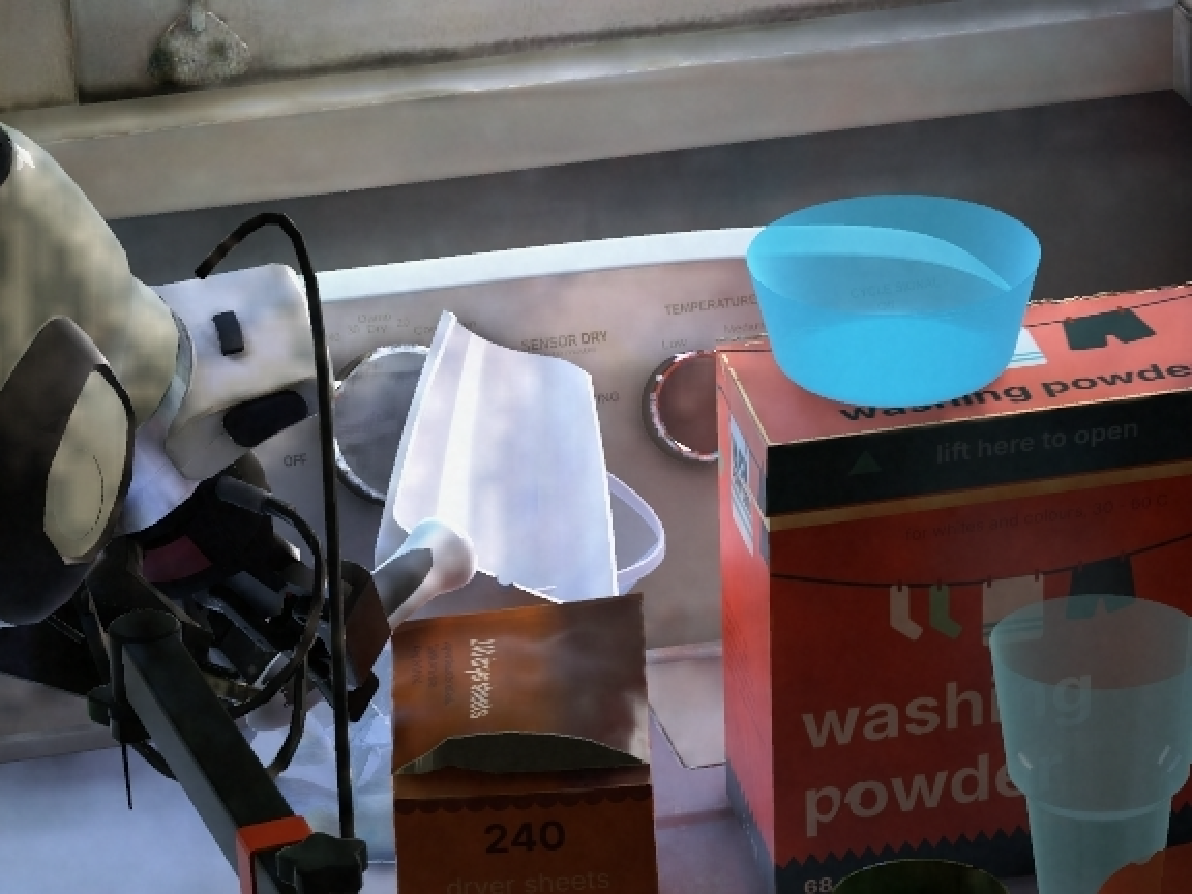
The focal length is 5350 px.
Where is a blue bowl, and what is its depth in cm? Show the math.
Location: (851, 334)
Endpoints: (757, 301), (1028, 301)
Size in pixels = 1028 − 757 = 271 px
Real size ≈ 10.9 cm
Depth = focal length × real size / size in pixels = 5350 × 10.9 / 271 = 215.2 cm
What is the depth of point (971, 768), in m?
2.214
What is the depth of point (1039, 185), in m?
2.758
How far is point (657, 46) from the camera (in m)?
2.690
